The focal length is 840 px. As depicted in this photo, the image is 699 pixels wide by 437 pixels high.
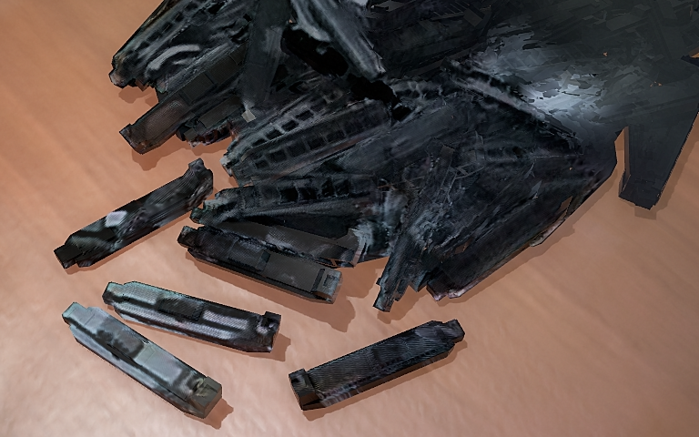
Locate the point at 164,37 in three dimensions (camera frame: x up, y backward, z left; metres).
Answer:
(0.092, -0.427, 0.094)

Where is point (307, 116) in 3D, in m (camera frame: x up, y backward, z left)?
(0.049, -0.403, 0.020)

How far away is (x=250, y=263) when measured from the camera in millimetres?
355

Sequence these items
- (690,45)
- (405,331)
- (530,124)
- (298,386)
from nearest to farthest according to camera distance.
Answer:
(298,386), (405,331), (530,124), (690,45)

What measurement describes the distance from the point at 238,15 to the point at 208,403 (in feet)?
0.682

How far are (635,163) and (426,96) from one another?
10.6 cm

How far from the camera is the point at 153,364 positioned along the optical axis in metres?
0.337

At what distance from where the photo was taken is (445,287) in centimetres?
36.6

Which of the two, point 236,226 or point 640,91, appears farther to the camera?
point 640,91

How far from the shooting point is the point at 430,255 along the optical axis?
0.356m

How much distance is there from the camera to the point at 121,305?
0.352m

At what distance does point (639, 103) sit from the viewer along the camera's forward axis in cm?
40.8

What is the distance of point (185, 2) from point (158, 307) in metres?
0.175

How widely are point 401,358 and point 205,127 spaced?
0.147 m

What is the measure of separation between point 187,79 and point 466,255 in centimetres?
16.3

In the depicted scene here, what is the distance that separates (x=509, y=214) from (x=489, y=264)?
27 mm

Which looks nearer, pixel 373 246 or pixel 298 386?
pixel 298 386

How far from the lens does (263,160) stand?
14.65 inches

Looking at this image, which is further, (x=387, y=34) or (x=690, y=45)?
(x=690, y=45)

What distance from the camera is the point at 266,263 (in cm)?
35.7

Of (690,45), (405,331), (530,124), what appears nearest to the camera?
(405,331)

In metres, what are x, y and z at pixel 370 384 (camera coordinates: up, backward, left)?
(-0.068, -0.341, -0.009)

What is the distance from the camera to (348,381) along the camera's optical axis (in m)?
0.337
